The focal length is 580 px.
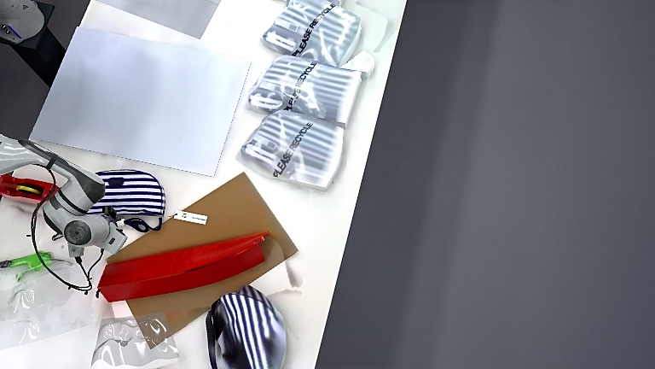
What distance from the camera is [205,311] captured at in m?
1.898

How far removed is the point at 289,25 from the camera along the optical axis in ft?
7.086

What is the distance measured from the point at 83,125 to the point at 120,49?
329 millimetres

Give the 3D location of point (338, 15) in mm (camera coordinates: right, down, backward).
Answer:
(40, -625, -2164)

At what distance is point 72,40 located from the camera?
2.213 meters

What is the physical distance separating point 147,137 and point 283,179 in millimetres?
521

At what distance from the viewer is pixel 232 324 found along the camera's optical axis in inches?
72.40

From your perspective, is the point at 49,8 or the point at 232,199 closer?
the point at 232,199

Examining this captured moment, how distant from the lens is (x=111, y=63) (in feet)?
7.160

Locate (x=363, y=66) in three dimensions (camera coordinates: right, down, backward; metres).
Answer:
(0.132, -0.431, -2.128)

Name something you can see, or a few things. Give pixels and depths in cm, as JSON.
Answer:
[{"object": "brown cardboard sheet", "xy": [240, 213], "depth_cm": 200.4}, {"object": "bagged striped pouch", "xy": [315, 84], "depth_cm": 206.5}, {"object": "clear bag", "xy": [137, 338], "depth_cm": 183.4}]

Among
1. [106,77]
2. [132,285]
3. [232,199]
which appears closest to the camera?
[132,285]

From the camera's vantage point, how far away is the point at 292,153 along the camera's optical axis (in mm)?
2002

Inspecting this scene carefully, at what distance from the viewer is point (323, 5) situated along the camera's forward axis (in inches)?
85.93

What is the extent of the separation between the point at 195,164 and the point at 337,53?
2.133 ft

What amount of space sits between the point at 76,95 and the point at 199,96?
0.450 metres

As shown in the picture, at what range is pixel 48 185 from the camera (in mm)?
1944

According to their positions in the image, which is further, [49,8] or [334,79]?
[49,8]
